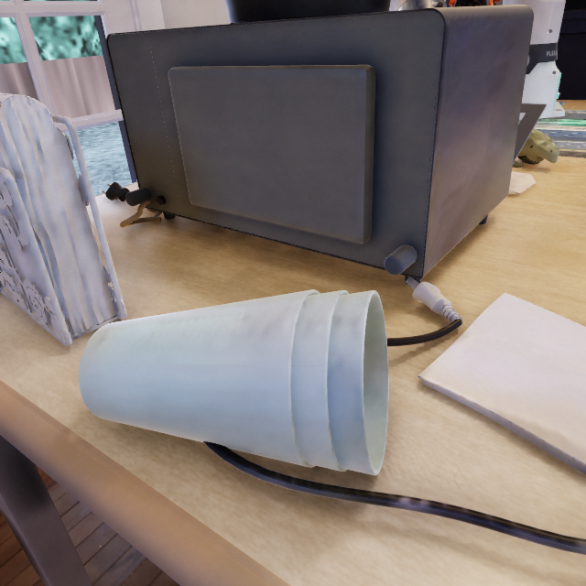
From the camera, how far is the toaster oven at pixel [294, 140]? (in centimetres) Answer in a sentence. Measured from the camera, the toaster oven at pixel [294, 140] is 36.9 cm away.
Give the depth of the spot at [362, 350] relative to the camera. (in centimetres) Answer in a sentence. The spot at [362, 350] lies at roughly 19.3 cm from the camera.
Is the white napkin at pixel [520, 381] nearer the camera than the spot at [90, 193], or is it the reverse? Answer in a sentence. Comparing how far the white napkin at pixel [520, 381] and the spot at [90, 193] are from the camera, the nearer is the white napkin at pixel [520, 381].
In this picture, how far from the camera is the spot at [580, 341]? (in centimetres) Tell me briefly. The spot at [580, 341] is at a depth of 31.5 cm.
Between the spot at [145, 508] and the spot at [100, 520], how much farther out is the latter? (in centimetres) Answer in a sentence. The front-to-back separation from the spot at [145, 508] back to the spot at [100, 520] is 101.2 cm.
